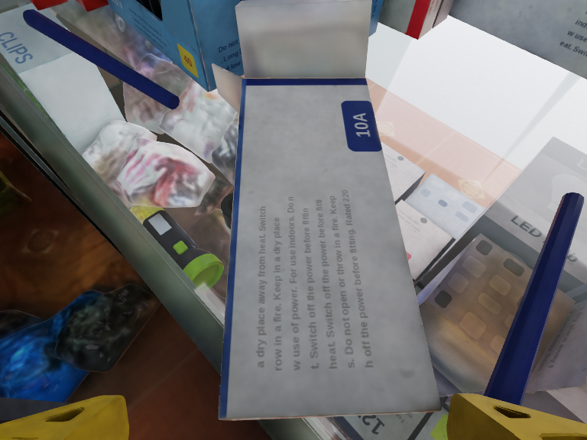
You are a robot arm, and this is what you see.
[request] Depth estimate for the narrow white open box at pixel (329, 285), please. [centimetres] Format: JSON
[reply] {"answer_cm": 10.3}
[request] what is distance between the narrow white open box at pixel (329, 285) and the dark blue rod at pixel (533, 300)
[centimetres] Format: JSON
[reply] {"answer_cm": 7.9}
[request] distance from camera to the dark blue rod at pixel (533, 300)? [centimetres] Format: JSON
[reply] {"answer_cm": 12.2}
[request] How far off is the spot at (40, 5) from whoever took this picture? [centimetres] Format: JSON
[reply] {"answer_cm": 22.8}
